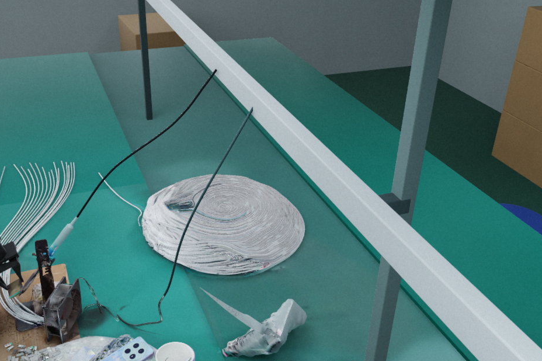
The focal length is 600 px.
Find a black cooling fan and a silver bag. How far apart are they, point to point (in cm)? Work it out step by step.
Black cooling fan: pixel (61, 304), depth ≈ 143.3 cm
Silver bag: pixel (266, 335), depth ≈ 142.2 cm
Difference in the image plane ≈ 49.1 cm
Depth difference = 143.3 − 142.2 = 1.1 cm
Distance = √(difference in the image plane² + depth difference²) = √(49.1² + 1.1²) = 49.1 cm
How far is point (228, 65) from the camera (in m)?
1.287
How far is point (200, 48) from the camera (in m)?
1.454
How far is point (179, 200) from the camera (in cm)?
194.4
